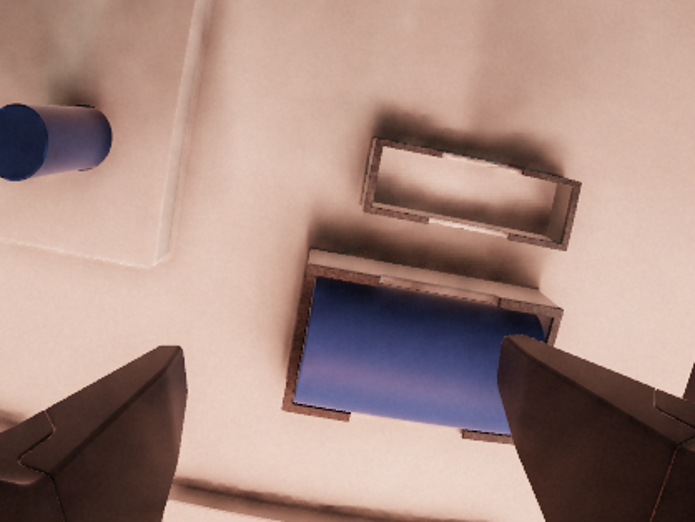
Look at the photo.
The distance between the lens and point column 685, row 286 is 6.7 inches.
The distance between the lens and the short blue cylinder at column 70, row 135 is 4.7 inches.
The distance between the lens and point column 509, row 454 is 7.1 inches.
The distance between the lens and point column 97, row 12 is 5.4 inches.
